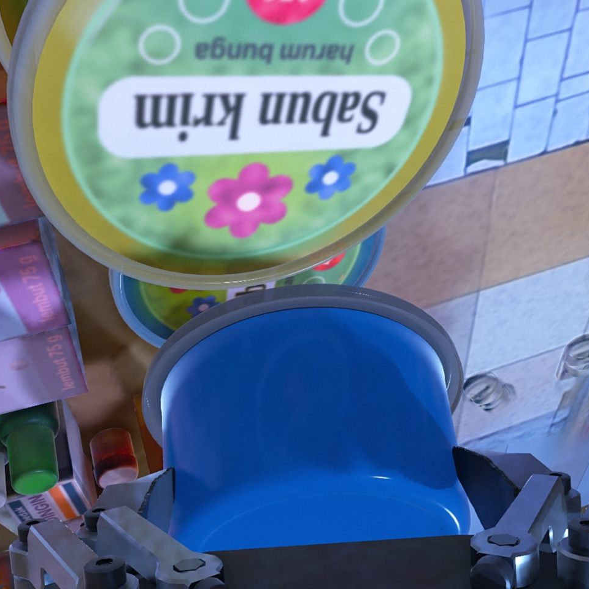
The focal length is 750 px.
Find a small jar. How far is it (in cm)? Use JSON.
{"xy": [110, 448], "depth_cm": 44.9}
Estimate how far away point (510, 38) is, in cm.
139.6
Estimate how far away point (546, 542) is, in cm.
14.4
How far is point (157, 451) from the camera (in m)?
0.419
